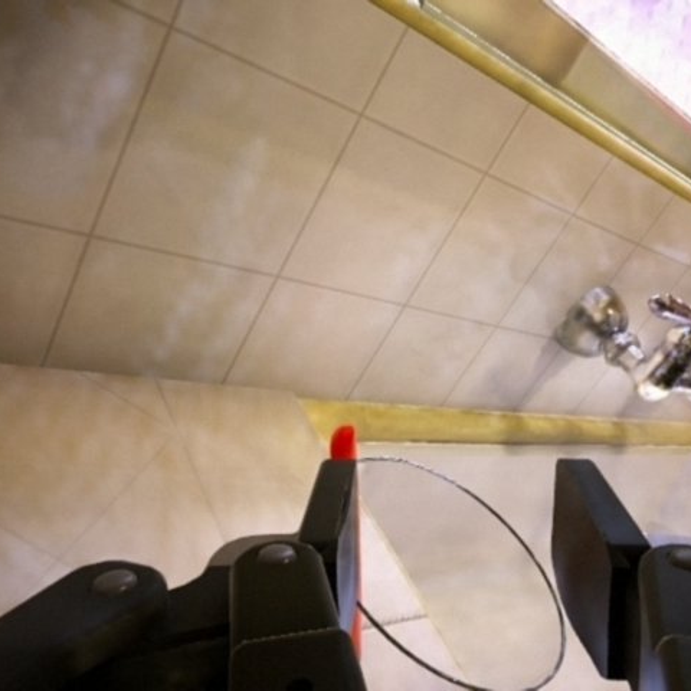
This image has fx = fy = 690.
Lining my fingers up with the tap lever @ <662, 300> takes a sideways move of 18.6 centimeters right.
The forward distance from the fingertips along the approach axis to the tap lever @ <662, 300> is 39.4 centimeters.
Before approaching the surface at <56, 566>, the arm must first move 15.5 centimeters left and 9.1 centimeters down.
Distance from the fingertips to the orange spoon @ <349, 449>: 6.0 centimeters.
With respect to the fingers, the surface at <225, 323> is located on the left.
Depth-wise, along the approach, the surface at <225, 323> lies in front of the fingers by 28.9 centimeters.
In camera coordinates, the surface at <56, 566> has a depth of 28.5 centimeters.
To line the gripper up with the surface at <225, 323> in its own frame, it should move 12.2 centimeters left and 1.7 centimeters down.
